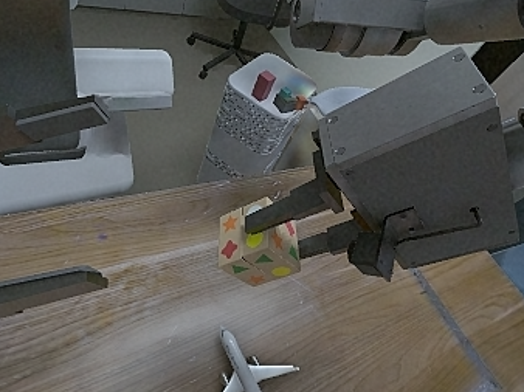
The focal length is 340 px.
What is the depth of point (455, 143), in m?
0.17
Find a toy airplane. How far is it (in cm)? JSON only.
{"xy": [250, 378], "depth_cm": 40.1}
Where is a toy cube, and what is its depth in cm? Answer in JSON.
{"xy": [237, 256], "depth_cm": 26.8}
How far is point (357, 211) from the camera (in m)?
0.23
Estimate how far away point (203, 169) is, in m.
1.58
